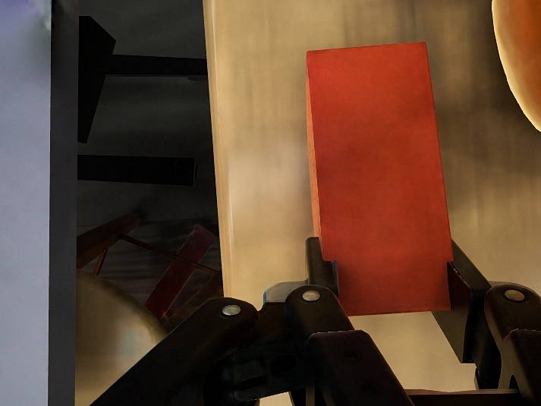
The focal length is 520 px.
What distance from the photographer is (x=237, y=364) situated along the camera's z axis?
0.113 m

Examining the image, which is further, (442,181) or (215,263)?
(215,263)

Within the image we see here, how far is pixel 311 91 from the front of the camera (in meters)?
0.155

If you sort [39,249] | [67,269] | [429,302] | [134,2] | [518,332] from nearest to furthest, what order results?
[518,332]
[429,302]
[39,249]
[67,269]
[134,2]

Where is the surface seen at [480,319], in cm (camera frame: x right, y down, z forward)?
(5.1, 2.8, 12.6)

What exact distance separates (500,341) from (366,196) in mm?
55

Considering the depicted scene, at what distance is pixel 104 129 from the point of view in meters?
1.208

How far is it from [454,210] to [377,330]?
5.4cm

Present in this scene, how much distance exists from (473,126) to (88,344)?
0.434 meters

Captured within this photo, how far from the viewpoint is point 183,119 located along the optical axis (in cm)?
120.7

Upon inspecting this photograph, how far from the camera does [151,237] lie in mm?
1215

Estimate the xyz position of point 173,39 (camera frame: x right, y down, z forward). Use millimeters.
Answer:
(-224, -375, 1201)

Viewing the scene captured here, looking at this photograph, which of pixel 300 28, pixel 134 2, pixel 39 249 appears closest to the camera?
pixel 300 28

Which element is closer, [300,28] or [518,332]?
[518,332]

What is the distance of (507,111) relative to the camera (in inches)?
7.68

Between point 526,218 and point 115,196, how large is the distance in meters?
1.114

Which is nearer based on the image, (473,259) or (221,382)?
(221,382)

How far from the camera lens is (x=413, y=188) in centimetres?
14.8

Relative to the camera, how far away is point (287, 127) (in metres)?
0.195

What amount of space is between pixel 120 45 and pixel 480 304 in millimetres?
1210

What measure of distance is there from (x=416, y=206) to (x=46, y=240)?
8.30 inches

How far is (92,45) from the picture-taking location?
0.723 metres

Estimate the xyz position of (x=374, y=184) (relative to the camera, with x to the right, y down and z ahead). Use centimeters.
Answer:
(3.0, -0.5, 14.9)
